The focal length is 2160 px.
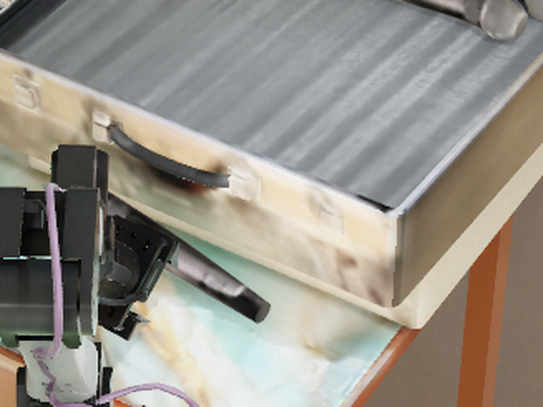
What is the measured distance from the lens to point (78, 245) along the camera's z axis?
5.755ft

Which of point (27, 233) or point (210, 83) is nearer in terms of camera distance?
point (27, 233)

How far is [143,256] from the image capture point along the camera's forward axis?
2.15 metres

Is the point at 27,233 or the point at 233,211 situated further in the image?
the point at 233,211

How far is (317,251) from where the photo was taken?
7.054 ft

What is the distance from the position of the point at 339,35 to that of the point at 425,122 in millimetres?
169

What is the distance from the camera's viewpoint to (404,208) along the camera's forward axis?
2.07 meters

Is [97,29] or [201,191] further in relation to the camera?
[97,29]

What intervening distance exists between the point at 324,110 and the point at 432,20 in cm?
19.6

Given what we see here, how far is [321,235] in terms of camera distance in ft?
7.00

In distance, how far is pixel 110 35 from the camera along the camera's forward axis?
2343 millimetres

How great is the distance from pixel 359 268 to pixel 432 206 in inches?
3.68

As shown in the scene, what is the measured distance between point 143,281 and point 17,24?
35.4 cm

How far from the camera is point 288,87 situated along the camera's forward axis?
227.9 cm

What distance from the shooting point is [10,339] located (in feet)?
5.82

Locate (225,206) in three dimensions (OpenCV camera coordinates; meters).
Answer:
(-0.047, 0.003, 2.187)

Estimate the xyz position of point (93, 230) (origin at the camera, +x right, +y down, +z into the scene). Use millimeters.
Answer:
(-145, 22, 1761)
